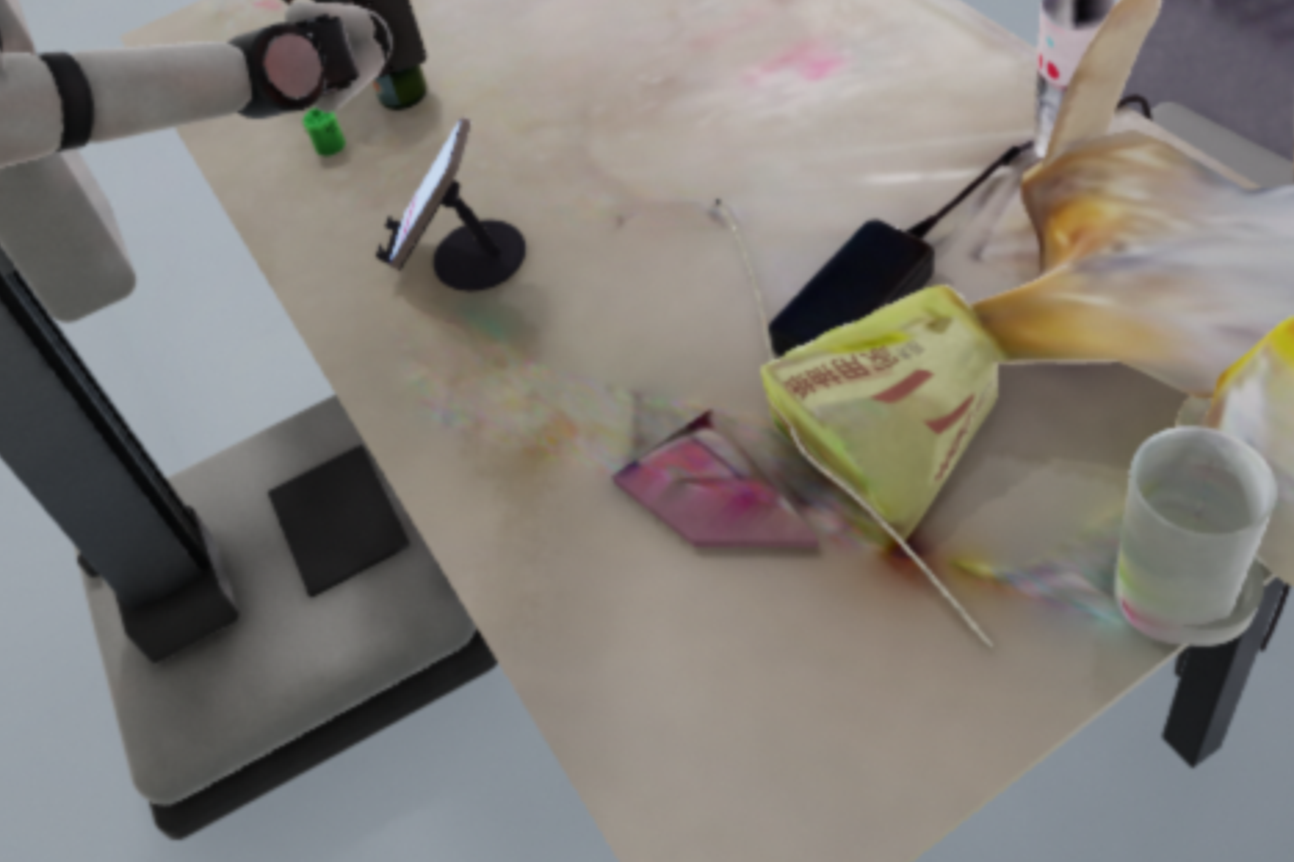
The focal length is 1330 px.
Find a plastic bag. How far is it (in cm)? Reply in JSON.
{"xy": [1123, 214], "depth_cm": 112.9}
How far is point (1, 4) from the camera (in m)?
1.125
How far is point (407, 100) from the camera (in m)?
1.544
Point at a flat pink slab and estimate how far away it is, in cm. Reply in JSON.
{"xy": [692, 462], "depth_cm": 113.0}
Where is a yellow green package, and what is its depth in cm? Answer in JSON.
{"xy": [924, 401], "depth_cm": 106.3}
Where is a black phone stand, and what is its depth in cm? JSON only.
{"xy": [471, 258], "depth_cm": 135.6}
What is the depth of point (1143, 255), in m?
1.086
